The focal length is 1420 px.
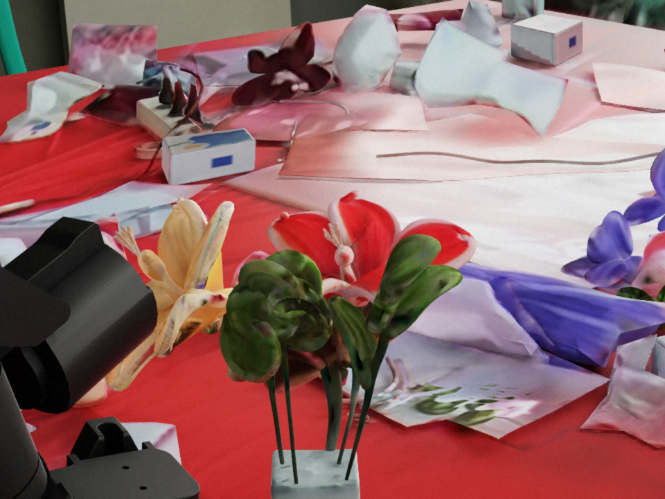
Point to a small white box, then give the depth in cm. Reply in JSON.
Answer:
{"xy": [197, 161], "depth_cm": 167.8}

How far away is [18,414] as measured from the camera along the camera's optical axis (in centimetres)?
56.4

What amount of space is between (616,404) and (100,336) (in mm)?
582

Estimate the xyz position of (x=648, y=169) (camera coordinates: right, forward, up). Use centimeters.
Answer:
(36.6, 165.0, 9.3)

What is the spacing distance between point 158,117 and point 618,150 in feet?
1.949

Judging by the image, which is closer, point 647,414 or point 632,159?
point 647,414

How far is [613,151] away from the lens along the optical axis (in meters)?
1.728

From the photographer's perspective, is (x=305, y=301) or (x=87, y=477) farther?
(x=305, y=301)

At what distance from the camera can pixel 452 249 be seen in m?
0.827

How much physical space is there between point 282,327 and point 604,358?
48.0cm

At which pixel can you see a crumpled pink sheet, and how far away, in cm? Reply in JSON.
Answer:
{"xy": [659, 414], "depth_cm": 104.0}

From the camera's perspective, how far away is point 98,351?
59.0cm

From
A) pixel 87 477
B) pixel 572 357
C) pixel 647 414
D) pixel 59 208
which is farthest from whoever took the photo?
pixel 59 208

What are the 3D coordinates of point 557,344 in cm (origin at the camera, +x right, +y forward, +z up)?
(18.1, 114.5, -7.6)

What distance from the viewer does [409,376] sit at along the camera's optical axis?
3.764ft

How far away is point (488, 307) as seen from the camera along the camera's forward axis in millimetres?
1177

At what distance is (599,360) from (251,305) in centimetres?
49.1

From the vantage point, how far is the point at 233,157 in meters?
1.697

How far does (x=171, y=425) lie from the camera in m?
1.000
